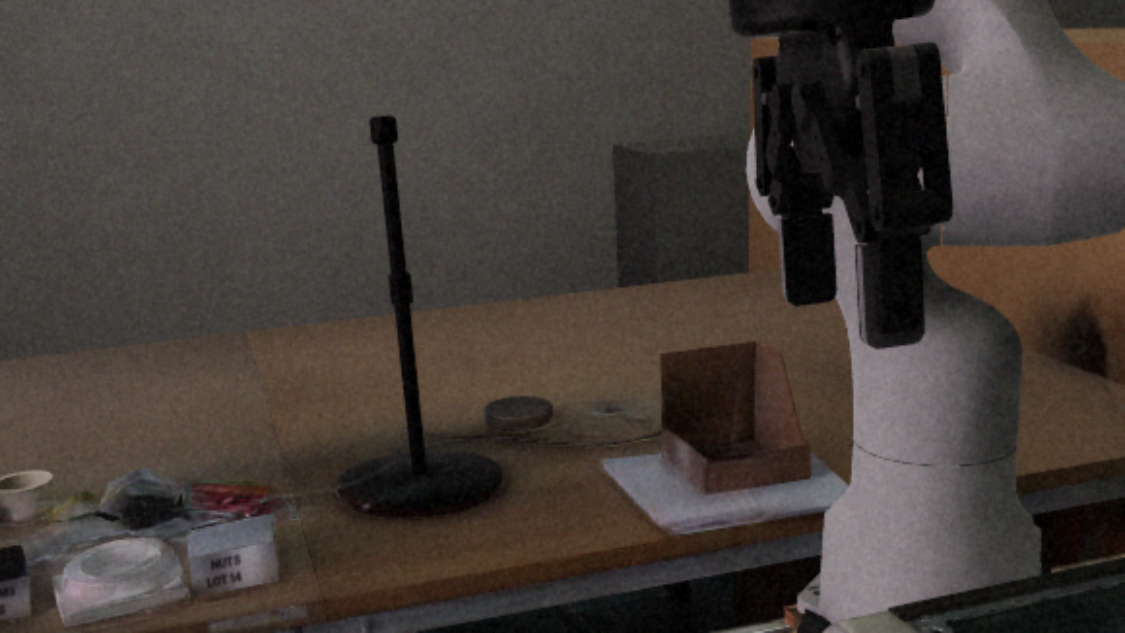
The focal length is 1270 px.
- 8 cm wide hole, the cardboard box located at [707, 397] pass or not
(Y/N)
- N.
- Check whether the width of the small box located at [255, 552] is under 6.8 cm. (Y/N)
- N.
- Out of the cardboard box located at [707, 397] and the small box located at [255, 552], which is closer in?
- The small box.
- What distance is the black stand located at [386, 496] from the camera at, in centimeters?
- 145 cm.
